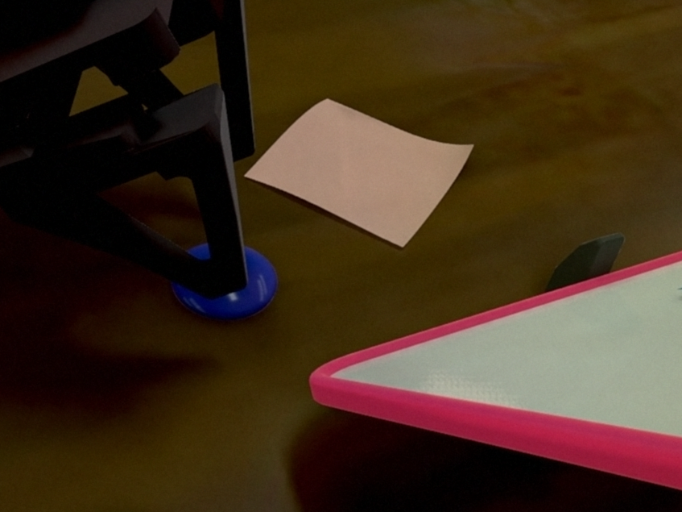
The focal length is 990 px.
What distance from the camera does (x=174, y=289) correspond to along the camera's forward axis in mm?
358

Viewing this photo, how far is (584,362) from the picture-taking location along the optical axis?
0.814 ft

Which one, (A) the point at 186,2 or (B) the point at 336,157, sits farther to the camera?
(B) the point at 336,157

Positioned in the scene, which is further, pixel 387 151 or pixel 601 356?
pixel 387 151

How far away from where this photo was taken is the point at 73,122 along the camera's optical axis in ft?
0.876

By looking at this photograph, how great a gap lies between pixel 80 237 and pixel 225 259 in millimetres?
45

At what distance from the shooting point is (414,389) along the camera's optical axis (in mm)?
261

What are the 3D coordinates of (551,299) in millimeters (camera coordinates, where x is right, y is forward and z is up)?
(75, 352, -15)

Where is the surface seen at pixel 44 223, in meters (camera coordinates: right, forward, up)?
(-0.083, 0.274, 0.009)

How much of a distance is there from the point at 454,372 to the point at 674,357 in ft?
0.202

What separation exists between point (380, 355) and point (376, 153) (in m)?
0.139

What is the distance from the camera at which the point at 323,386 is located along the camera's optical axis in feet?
0.938

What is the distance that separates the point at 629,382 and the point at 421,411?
0.048 m

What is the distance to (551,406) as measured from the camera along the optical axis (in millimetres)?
214

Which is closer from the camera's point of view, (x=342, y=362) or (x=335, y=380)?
(x=335, y=380)

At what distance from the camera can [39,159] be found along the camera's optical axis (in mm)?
256

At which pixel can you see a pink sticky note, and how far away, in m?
[382, 176], 0.427 m

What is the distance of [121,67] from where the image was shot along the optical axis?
0.247 metres
